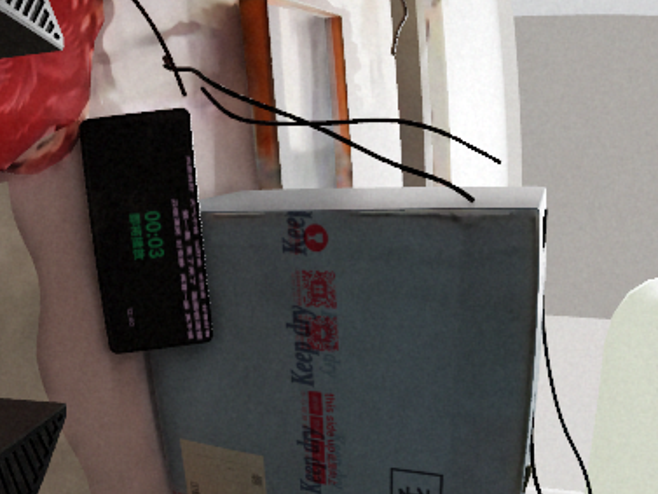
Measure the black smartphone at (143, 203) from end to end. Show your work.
True size ≈ 15.4 cm
Endpoints: (133, 113), (159, 348)
Size in the image = √((159 - 133)² + (348 - 113)²) = 236 px
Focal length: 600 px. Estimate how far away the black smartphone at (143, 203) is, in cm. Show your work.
Distance from the camera = focal length · true size / size in the image = 600 · 15.4 / 236 = 39.2 cm
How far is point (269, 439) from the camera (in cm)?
40.6
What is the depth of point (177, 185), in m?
0.373
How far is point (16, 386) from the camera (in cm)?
31.7
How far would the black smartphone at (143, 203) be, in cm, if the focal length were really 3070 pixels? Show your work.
Distance from the camera = focal length · true size / size in the image = 3070 · 15.4 / 236 = 200.3 cm
